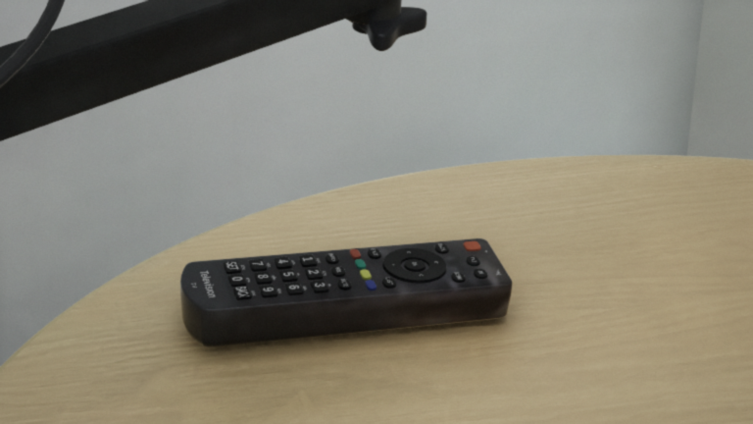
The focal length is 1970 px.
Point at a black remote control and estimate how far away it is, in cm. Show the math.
Location: (333, 286)
Opposite edges: (181, 306), (510, 278)
Apparent span = sqrt((510 - 181)^2 + (306 - 278)^2) = 330 px
True span: about 16.1 cm
Depth = focal length * true span / apparent span = 1970 * 16.1 / 330 = 96.1 cm
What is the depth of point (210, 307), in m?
0.916
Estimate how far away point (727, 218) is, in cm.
107.5
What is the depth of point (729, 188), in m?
1.106
